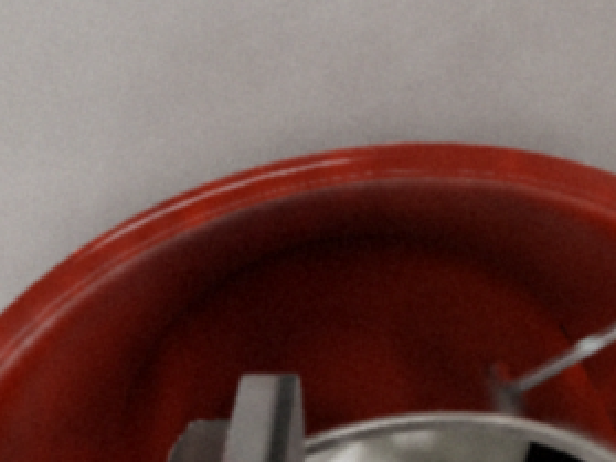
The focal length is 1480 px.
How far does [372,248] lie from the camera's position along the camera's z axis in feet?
0.841

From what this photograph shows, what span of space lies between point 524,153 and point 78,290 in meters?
0.065

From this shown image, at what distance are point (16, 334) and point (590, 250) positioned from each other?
0.101 m

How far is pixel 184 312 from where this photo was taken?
26.2cm

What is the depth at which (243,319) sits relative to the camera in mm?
246

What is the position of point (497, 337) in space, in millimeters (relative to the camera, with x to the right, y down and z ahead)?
(30, 17, 236)

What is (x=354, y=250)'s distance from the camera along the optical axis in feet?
0.839

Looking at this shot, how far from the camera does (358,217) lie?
0.845 feet

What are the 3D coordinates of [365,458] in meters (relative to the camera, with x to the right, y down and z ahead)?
(0.011, 0.044, 0.284)

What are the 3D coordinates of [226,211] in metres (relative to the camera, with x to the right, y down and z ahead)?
(-0.011, -0.003, 0.205)

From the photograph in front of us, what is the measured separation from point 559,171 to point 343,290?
49mm

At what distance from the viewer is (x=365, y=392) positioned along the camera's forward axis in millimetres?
215

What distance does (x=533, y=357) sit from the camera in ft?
0.774

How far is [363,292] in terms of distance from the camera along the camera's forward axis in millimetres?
242

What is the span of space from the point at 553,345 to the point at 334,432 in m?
0.060

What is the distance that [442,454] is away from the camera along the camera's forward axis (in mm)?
286
